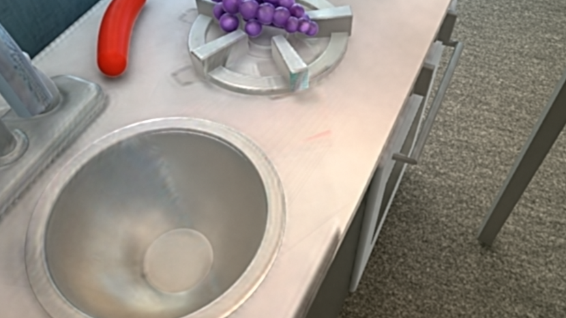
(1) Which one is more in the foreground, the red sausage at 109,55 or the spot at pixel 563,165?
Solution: red sausage at 109,55
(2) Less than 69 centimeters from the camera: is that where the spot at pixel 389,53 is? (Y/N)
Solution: Y
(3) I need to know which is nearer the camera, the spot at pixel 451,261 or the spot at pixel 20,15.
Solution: spot at pixel 20,15
